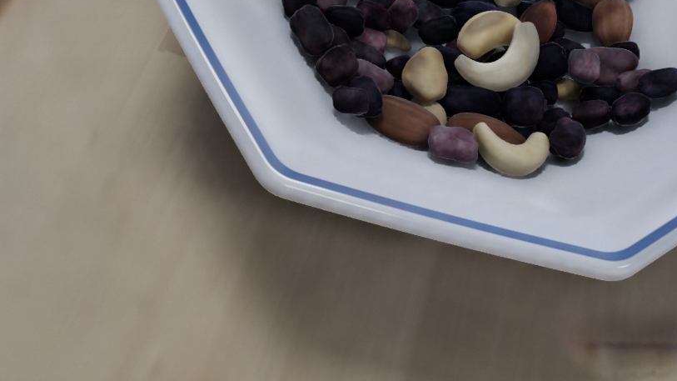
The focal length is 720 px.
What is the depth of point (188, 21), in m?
0.144
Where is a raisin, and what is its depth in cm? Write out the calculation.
Position in the image: (517, 111)
Edges: (502, 106), (544, 106)
Apparent span = 544 - 502 = 42 px
Actual span ≈ 1.1 cm
Distance = focal length × actual span / apparent span = 720 × 1.1 / 42 = 18.9 cm
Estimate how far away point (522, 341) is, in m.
0.179
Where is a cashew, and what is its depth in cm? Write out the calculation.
Position in the image: (518, 64)
Edges: (468, 81), (539, 42)
Apparent span = √((539 - 468)² + (81 - 42)²) = 81 px
Actual span ≈ 2.1 cm
Distance = focal length × actual span / apparent span = 720 × 2.1 / 81 = 18.7 cm
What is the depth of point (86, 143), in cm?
17.9
